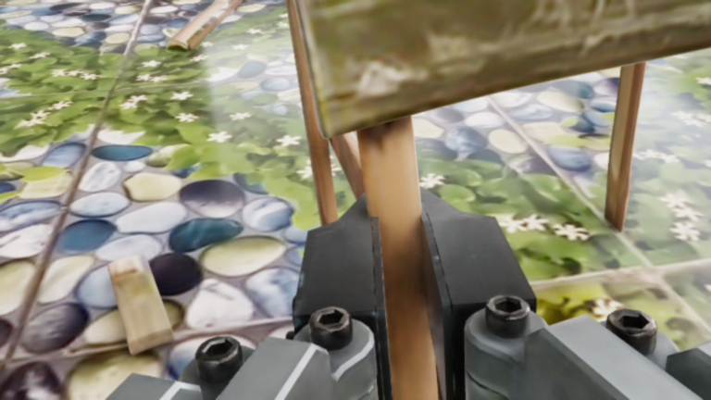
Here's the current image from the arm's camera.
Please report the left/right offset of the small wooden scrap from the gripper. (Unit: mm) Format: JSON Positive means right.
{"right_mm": -134}

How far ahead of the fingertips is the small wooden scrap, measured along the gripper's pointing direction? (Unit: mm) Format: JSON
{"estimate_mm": 166}

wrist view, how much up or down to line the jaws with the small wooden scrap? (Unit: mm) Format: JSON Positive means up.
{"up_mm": -144}

